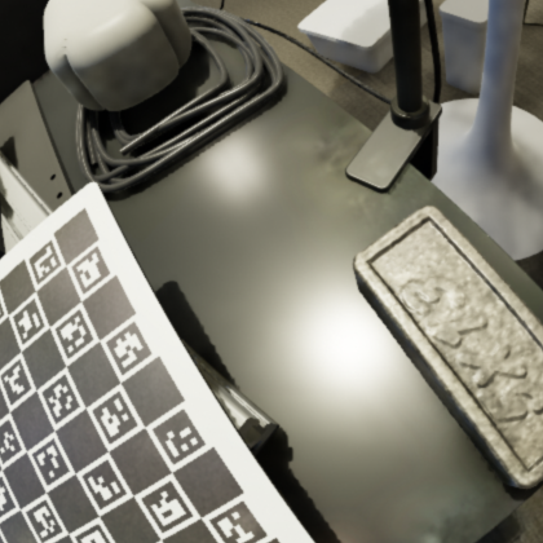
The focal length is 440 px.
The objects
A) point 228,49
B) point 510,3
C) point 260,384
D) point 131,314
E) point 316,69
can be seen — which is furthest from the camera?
point 316,69

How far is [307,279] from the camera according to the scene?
22.9cm

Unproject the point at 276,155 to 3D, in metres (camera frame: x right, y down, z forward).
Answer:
(0.002, -0.072, 0.269)

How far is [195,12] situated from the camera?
35.3 centimetres

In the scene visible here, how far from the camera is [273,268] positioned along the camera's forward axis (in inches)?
9.36

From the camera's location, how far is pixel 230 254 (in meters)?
0.249

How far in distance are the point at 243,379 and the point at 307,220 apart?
93mm

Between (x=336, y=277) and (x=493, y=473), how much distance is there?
124 mm

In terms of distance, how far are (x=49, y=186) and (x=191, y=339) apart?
0.606ft

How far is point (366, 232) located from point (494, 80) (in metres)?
0.729

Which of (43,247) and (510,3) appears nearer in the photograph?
(43,247)

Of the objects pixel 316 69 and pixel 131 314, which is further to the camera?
pixel 316 69

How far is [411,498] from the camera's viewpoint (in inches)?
6.75

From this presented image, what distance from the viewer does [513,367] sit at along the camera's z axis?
156mm

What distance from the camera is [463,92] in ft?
3.903

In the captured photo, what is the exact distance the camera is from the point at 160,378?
0.160 metres

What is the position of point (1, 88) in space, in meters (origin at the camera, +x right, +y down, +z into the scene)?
(-0.308, -0.206, 0.405)
